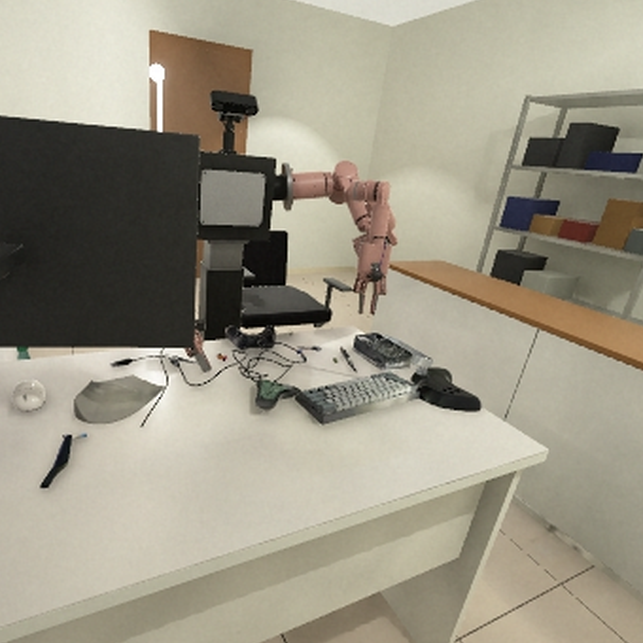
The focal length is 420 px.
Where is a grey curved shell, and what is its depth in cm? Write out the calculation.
Position in the image: (120, 398)
Edge pixels: (74, 405), (158, 393)
Apparent span = √((158 - 74)² + (405 - 393)²) = 85 px
Real span ≈ 18.0 cm
Depth = focal length · real span / apparent span = 420 · 18.0 / 85 = 88.9 cm
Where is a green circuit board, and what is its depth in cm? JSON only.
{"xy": [277, 390], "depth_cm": 97.6}
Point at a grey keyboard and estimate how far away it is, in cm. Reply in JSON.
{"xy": [331, 399], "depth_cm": 94.4}
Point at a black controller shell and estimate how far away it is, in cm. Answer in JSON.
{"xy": [434, 390], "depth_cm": 103.8}
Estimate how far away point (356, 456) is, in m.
0.82
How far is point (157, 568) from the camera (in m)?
0.57
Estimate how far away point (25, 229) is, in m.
0.69
